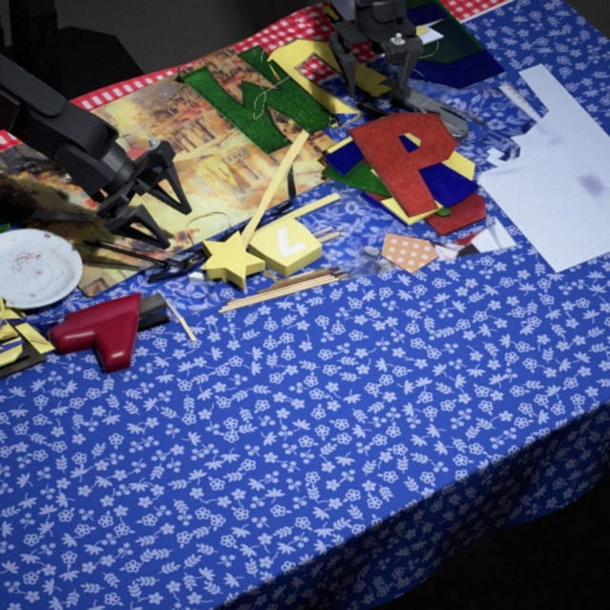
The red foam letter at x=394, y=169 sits 3.48 meters from the camera.
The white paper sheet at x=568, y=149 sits 3.56 meters from the camera.
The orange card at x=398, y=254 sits 3.40 meters from the camera.
